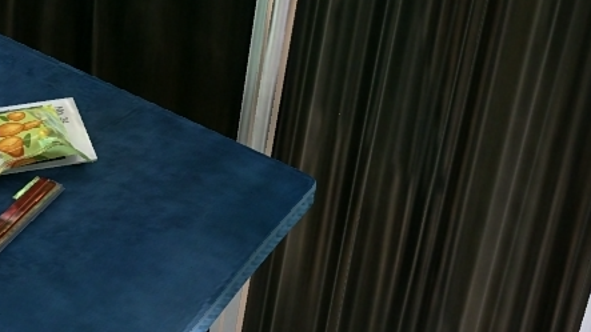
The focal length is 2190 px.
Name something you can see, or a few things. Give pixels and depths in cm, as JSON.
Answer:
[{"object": "green snack bag", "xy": [47, 132], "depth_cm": 193.0}]

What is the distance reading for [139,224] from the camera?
6.270ft

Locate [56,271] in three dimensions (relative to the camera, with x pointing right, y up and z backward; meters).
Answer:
(-0.203, -0.089, -1.855)

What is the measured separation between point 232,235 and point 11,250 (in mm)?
194

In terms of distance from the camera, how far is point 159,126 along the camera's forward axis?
201.5 centimetres

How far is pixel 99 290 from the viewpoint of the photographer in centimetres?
184.4

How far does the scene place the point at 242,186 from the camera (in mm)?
1965

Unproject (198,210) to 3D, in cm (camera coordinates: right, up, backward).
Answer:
(-8.6, -3.9, -193.4)

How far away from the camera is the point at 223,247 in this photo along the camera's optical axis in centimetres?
190.1

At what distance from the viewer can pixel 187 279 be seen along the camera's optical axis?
6.123ft

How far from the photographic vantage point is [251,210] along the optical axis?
1.942 metres

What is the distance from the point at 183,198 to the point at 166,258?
0.080m

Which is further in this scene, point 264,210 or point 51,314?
point 264,210

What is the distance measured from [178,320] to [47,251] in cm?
13.5

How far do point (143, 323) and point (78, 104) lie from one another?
287 mm

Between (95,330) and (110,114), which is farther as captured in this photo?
(110,114)

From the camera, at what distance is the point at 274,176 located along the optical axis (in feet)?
6.494
